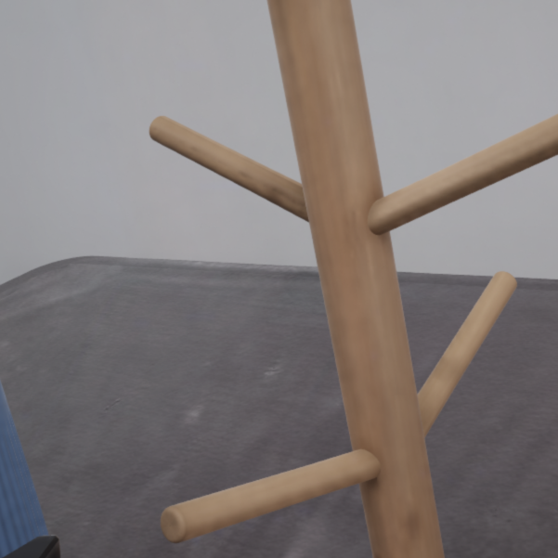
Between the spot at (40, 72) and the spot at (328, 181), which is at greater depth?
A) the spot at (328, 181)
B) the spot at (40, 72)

B) the spot at (40, 72)

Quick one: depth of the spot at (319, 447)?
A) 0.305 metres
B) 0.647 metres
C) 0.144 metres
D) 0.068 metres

B) 0.647 metres

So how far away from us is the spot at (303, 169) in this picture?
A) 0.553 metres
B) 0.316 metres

B) 0.316 metres

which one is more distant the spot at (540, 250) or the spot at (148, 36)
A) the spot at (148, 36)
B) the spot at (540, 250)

A) the spot at (148, 36)

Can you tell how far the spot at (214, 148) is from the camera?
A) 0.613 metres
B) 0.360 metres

B) 0.360 metres

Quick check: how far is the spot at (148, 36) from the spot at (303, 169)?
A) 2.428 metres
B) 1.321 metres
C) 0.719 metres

C) 0.719 metres

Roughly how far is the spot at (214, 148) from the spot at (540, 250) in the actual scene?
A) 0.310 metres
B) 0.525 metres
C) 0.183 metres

B) 0.525 metres

